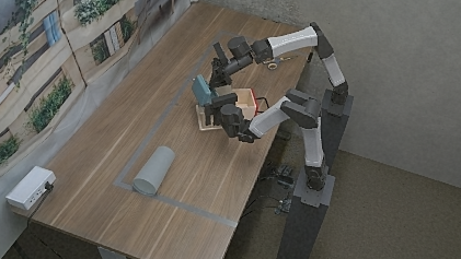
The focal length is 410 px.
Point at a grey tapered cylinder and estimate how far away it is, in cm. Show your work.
Pixel: (162, 153)
Opposite edges: (140, 192), (171, 149)
Size in the image = sqrt((171 - 140)**2 + (192 - 149)**2) = 53 px
Physical size ~ 18.5 cm
Depth = focal length * physical size / size in the image = 410 * 18.5 / 53 = 143.1 cm
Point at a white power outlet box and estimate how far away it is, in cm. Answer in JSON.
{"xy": [25, 197], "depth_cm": 134.0}
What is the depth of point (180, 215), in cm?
141.5
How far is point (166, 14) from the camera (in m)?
2.09
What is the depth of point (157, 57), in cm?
198.2
